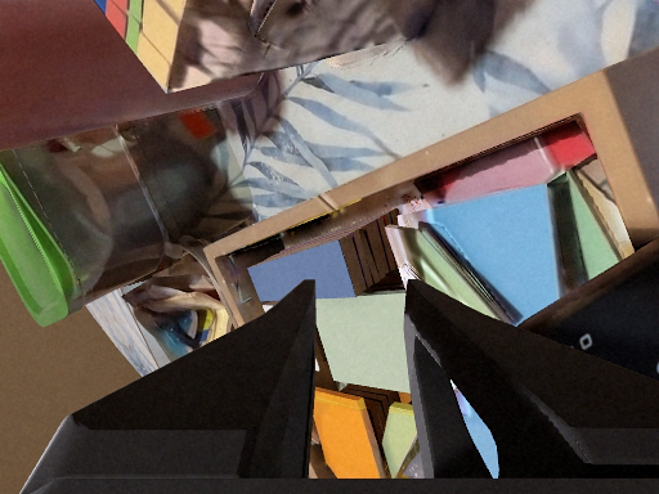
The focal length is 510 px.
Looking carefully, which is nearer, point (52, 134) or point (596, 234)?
point (596, 234)

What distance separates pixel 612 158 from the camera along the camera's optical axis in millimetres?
157

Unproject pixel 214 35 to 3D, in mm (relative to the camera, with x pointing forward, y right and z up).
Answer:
(172, -38, 71)

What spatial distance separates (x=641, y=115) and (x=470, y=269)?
104 mm

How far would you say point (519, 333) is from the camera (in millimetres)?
75

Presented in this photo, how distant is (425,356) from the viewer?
0.110 meters

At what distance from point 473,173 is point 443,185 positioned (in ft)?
0.067

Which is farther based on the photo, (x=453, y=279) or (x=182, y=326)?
(x=182, y=326)

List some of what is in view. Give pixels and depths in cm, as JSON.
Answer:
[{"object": "pale green tile shard", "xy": [404, 432], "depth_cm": 28.9}]

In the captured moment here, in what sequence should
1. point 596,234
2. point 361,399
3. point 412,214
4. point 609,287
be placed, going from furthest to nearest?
point 361,399, point 412,214, point 596,234, point 609,287

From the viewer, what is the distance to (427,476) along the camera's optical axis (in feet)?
0.328

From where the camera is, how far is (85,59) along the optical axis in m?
0.273

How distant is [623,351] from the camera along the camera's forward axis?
137mm

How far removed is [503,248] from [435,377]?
13.7 centimetres

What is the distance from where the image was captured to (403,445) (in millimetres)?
294

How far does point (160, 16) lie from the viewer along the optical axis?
0.164 metres

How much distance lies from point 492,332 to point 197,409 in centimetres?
4.5

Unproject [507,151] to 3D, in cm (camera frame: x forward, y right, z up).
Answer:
(22.2, 7.7, 4.1)
